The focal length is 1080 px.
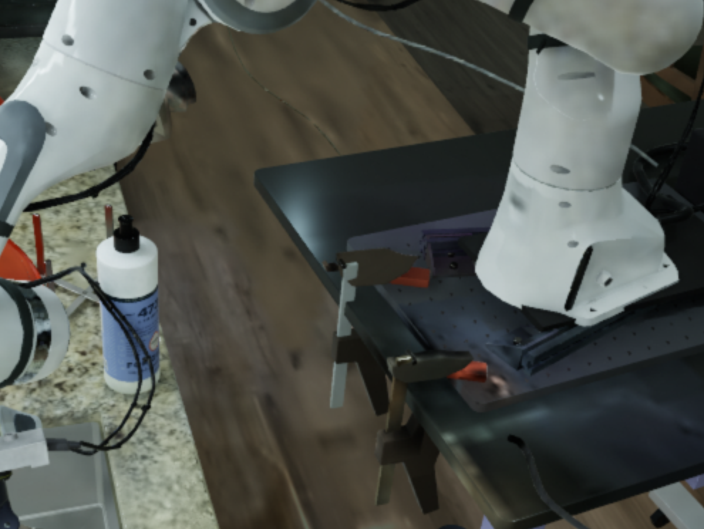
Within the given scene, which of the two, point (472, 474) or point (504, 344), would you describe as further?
point (504, 344)

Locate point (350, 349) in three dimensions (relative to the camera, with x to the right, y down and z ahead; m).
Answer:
(-0.002, 0.095, 1.215)

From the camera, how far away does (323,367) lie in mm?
2595

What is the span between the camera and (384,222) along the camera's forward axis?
131.8cm

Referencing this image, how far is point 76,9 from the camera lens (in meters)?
0.878

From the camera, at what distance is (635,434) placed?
104.5 cm

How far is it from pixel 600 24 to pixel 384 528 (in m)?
1.501

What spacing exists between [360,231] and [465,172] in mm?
210

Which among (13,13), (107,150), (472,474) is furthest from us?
(13,13)

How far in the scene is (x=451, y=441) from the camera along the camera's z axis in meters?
1.015

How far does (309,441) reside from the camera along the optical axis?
2.386 meters

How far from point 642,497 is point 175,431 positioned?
4.862ft

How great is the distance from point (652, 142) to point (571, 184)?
0.543 meters

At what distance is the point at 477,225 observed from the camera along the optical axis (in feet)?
4.288

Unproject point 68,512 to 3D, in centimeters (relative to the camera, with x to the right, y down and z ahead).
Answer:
(-32.7, 28.6, 123.6)

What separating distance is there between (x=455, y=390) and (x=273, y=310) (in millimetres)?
1710

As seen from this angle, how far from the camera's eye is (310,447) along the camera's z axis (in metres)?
2.372

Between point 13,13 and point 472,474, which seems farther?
point 13,13

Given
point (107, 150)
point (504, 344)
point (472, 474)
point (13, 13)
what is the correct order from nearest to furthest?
point (107, 150) < point (472, 474) < point (504, 344) < point (13, 13)

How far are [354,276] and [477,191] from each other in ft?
0.986

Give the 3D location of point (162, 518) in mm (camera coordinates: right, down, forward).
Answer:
(-185, 249, 1049)

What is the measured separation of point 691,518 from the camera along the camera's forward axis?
217.7 cm

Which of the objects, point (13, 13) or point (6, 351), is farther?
point (13, 13)
